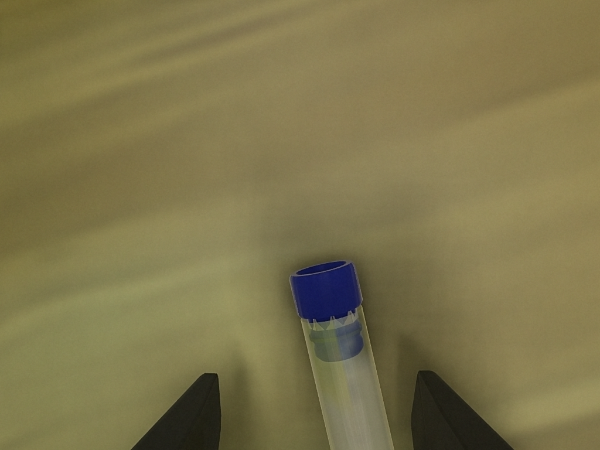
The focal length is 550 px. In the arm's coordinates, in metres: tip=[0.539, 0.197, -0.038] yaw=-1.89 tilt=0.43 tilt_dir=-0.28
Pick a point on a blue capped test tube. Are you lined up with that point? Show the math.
Blue capped test tube: pixel (365, 411)
Spot straight below the gripper: (316, 368)
Offset right in the picture ≈ 0.011 m
Offset up in the picture ≈ -0.009 m
Picture right, in the arm's axes = (cos(yaw), sin(yaw)) = (cos(-1.89), sin(-1.89)) = (-0.314, -0.949)
Picture up, in the arm's axes = (-sin(yaw), cos(yaw)) = (0.949, -0.314)
Move = offset right · picture right + offset up · picture up = 0.011 · (-0.314, -0.949) + (-0.009) · (0.949, -0.314) = (-0.012, -0.008) m
Target = tip + move = (0.539, 0.197) + (-0.012, -0.008) = (0.527, 0.189) m
Length of the move = √((-0.012)² + (-0.008)²) = 0.014 m
Lined up (within 0.02 m)? 0.014 < 0.02, so yes
